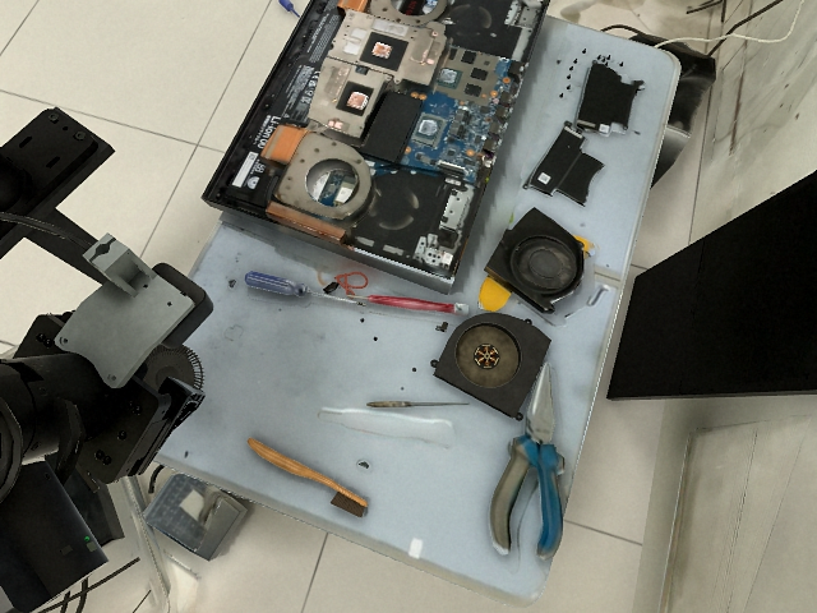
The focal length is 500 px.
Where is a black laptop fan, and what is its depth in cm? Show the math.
Location: (499, 379)
Endpoints: (453, 332), (536, 377)
Apparent size = sqrt((536 - 453)^2 + (377 - 332)^2) = 94 px
Physical size ≈ 8.6 cm
Depth = focal length * physical size / apparent size = 500 * 8.6 / 94 = 45.7 cm
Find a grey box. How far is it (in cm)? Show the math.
Location: (197, 505)
Endpoints: (159, 490), (229, 537)
Apparent size = sqrt((229 - 159)^2 + (537 - 490)^2) = 84 px
Physical size ≈ 10.9 cm
Depth = focal length * physical size / apparent size = 500 * 10.9 / 84 = 64.9 cm
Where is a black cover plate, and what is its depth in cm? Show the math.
Location: (599, 109)
Endpoints: (583, 93), (631, 113)
Apparent size = sqrt((631 - 583)^2 + (113 - 93)^2) = 52 px
Physical size ≈ 5.7 cm
Depth = focal length * physical size / apparent size = 500 * 5.7 / 52 = 54.8 cm
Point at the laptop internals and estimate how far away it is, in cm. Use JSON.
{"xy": [411, 54], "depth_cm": 53.3}
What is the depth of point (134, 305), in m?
0.309
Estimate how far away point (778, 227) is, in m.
0.533
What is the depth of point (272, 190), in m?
0.491
